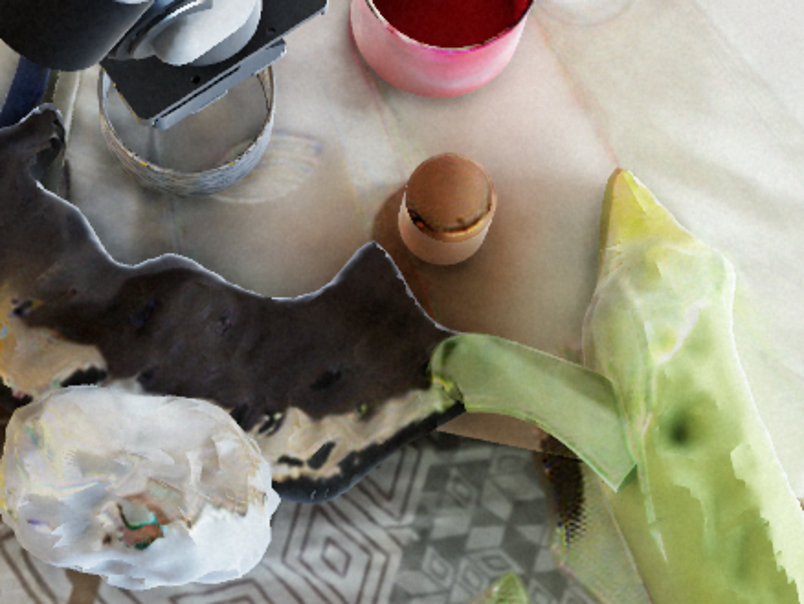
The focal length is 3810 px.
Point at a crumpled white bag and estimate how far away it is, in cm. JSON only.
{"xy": [111, 459], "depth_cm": 176.6}
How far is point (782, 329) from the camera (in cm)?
189.9
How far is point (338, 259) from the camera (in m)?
1.880
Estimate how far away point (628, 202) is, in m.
1.849
